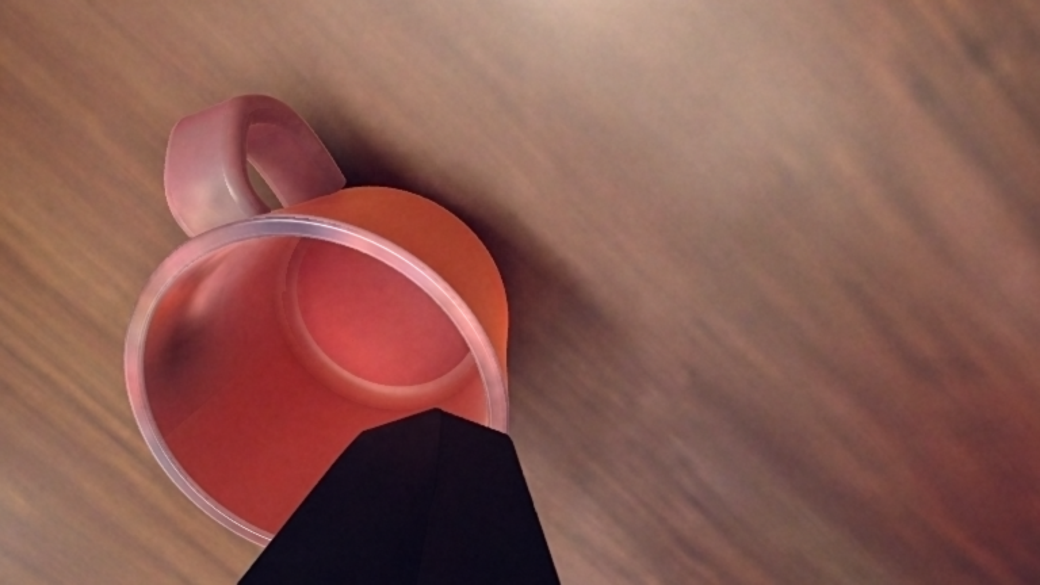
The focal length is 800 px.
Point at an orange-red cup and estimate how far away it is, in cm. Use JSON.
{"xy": [306, 313], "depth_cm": 15.8}
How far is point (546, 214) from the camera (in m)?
0.147
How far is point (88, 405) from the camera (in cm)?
17.9
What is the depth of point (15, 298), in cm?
17.1
